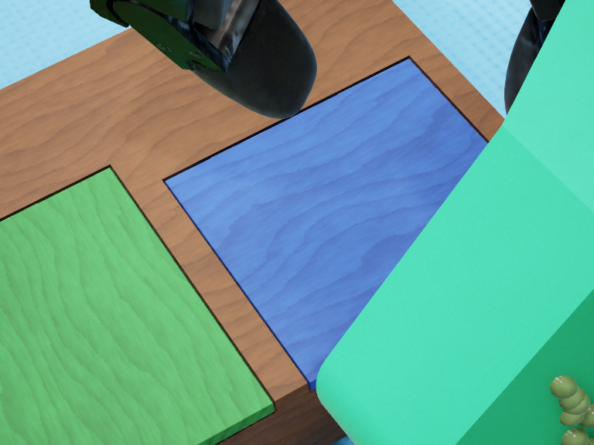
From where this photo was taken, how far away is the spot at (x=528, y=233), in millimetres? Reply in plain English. The camera depth at the spot at (x=528, y=233) is 201 millimeters.
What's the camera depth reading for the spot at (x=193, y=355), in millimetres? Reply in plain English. By my estimate, the spot at (x=193, y=355) is 386 millimeters from the camera.
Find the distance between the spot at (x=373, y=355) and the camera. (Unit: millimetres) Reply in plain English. The spot at (x=373, y=355) sits 214 millimeters from the camera.
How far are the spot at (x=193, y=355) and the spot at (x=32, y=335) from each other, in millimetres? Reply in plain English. The spot at (x=32, y=335) lies at a distance from the spot at (x=193, y=355) of about 42 millimeters.
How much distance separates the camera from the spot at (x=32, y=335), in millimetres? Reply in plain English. Looking through the camera, the spot at (x=32, y=335) is about 395 millimeters away.
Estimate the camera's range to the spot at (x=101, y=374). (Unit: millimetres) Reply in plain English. The spot at (x=101, y=374) is at a depth of 386 millimeters.
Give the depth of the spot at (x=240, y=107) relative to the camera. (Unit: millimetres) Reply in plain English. The range from the camera to the spot at (x=240, y=107) is 436 millimeters.
